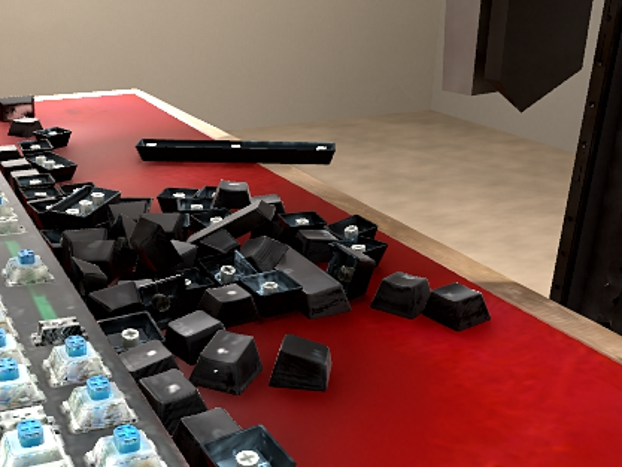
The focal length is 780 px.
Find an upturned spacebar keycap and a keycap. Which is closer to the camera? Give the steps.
Upturned spacebar keycap: at (291, 152), depth ≈ 45.7 cm
Keycap: at (272, 249), depth ≈ 29.9 cm
Depths: 29.9 < 45.7
Closer: keycap
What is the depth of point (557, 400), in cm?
23.0
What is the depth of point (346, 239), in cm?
32.4
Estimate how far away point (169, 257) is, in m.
0.286
